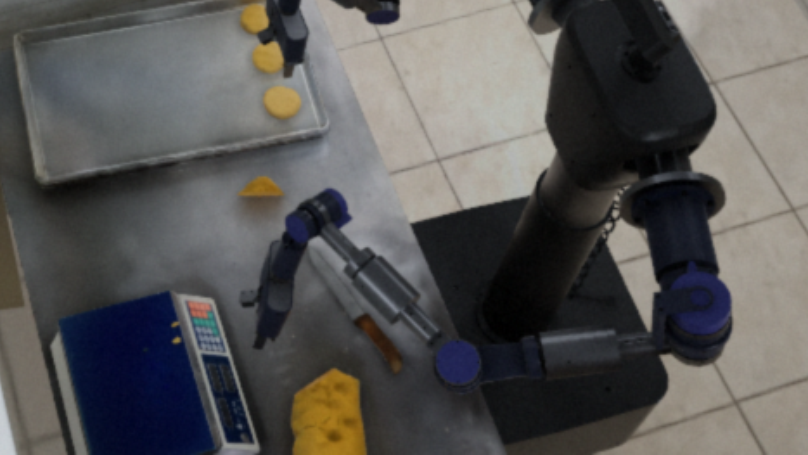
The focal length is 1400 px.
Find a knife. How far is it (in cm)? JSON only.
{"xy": [369, 326], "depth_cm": 275.3}
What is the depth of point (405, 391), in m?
2.698
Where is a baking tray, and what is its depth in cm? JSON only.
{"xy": [87, 99], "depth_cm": 301.6}
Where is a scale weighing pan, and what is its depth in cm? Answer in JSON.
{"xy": [134, 402], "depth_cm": 255.1}
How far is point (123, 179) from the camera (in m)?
2.945
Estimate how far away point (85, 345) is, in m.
2.611
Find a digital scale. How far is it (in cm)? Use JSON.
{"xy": [236, 429], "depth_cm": 258.6}
